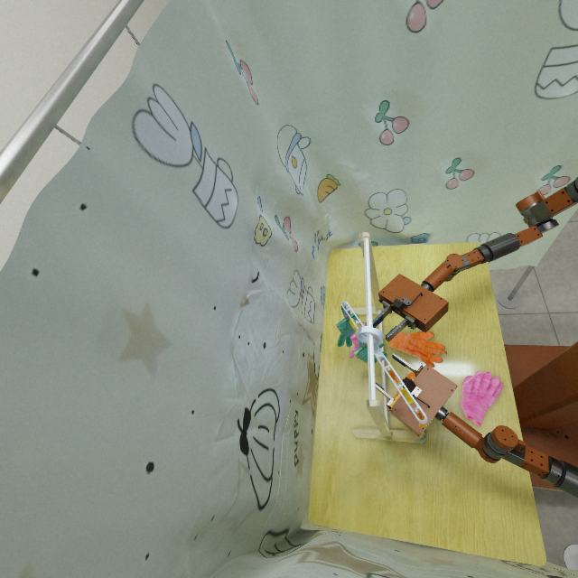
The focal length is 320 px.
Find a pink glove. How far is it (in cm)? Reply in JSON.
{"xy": [472, 402], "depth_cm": 99.0}
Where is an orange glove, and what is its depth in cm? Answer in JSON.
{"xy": [410, 342], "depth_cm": 112.5}
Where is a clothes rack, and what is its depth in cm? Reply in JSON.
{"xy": [390, 435], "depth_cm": 100.0}
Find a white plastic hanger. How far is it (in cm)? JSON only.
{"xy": [362, 329], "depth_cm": 73.4}
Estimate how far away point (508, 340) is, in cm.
174.1
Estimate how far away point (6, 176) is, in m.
0.277
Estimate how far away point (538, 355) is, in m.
1.429
